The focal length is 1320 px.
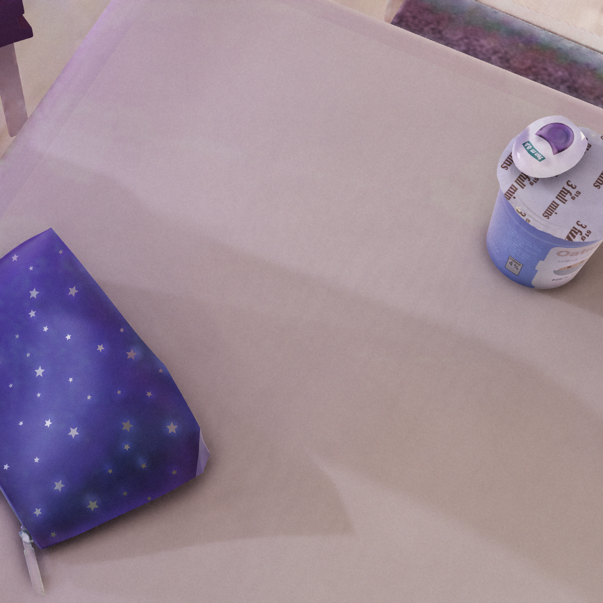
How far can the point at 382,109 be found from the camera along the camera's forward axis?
101.2 cm

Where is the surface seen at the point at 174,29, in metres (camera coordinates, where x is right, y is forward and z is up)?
(-0.099, 1.026, 0.211)

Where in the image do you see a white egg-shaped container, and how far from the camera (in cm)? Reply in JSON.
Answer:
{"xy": [545, 142], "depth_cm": 87.6}

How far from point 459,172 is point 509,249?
97mm

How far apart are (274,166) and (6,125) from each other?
3.395ft

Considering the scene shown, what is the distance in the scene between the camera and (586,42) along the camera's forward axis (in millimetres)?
1534

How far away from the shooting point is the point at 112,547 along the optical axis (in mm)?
808

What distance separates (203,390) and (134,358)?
0.075 metres

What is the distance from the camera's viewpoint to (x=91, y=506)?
2.606 feet

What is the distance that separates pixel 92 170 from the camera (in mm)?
949

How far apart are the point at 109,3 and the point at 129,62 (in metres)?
0.065

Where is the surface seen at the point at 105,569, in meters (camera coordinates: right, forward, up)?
(-0.119, 0.801, -0.162)

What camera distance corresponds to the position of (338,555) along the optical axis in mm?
824

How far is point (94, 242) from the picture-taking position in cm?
91.8

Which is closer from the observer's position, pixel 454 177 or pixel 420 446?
pixel 420 446

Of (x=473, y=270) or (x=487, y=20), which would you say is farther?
(x=487, y=20)

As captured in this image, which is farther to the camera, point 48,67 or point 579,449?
point 48,67

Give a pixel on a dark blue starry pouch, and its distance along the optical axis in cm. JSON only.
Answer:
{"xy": [108, 448], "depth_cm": 79.6}

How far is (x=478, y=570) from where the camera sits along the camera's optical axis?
0.830 metres
